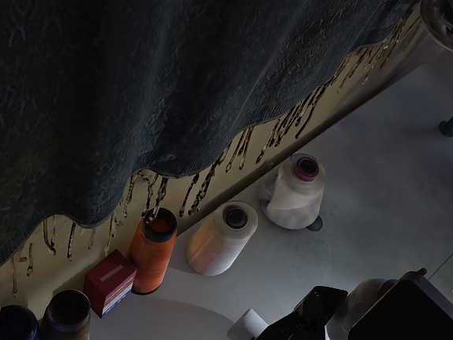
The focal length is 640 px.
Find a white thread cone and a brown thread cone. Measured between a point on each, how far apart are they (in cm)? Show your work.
White thread cone: at (225, 244), depth ≈ 64.9 cm
Brown thread cone: at (58, 318), depth ≈ 52.3 cm
Offset in the image plane ≈ 14.2 cm
Depth offset = 64.9 - 52.3 = 12.6 cm
Total distance = sqrt(offset in the image plane^2 + depth offset^2) = sqrt(14.2^2 + 12.6^2) = 19.0 cm
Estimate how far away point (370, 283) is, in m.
0.508
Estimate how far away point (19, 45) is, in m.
0.258
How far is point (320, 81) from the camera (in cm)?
59.5
